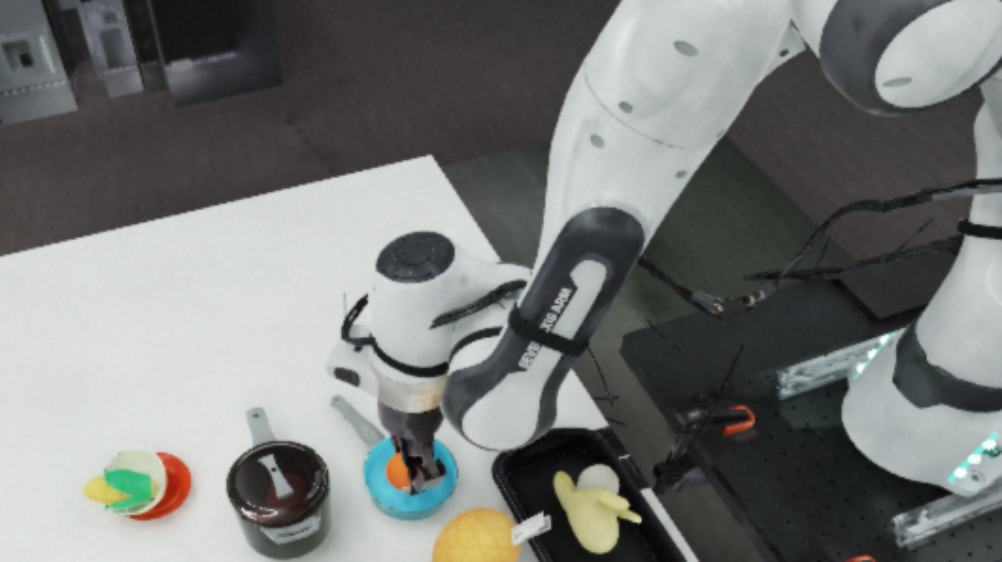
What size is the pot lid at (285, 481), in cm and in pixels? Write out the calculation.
Physical size ~ 11.1 cm
Edge pixels: (226, 481), (326, 481)
Size in pixels = 326 - 226 = 100 px
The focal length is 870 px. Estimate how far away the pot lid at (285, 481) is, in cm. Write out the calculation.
Distance from the camera = focal length * physical size / size in pixels = 870 * 11.1 / 100 = 96.6 cm
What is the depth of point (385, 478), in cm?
106.6
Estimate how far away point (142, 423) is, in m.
1.121
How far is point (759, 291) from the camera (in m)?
0.779
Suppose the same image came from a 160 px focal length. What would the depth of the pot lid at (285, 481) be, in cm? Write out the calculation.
Distance from the camera = focal length * physical size / size in pixels = 160 * 11.1 / 100 = 17.8 cm
